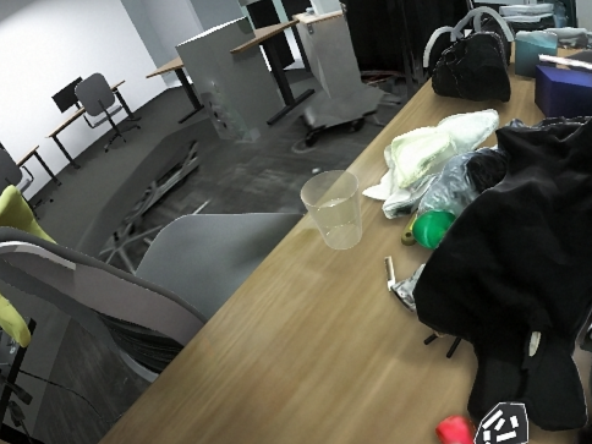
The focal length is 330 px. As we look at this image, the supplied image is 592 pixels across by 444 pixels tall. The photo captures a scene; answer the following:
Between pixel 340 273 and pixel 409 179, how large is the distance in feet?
0.665

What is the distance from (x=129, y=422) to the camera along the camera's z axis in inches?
15.51

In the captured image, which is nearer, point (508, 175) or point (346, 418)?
point (346, 418)

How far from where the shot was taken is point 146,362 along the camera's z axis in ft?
2.393

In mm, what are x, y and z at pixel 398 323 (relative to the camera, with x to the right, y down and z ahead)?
(134, 130, 407)

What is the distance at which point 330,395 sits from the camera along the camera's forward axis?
0.361 metres

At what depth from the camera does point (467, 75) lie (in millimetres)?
666

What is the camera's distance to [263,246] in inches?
32.13

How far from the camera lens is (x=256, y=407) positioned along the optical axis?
0.374 meters

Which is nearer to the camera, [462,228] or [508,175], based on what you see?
[462,228]

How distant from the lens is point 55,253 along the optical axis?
1.051ft

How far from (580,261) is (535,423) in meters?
0.185

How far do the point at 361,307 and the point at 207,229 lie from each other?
2.083ft

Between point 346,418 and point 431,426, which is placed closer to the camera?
point 431,426

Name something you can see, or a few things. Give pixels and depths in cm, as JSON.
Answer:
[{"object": "yellow cloth", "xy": [18, 217], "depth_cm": 34.6}, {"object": "black clothing", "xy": [566, 242], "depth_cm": 30.4}]

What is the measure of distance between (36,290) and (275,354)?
2.004 feet

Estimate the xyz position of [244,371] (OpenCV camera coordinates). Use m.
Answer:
(-0.070, 0.203, 0.420)

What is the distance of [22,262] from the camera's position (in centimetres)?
28.3
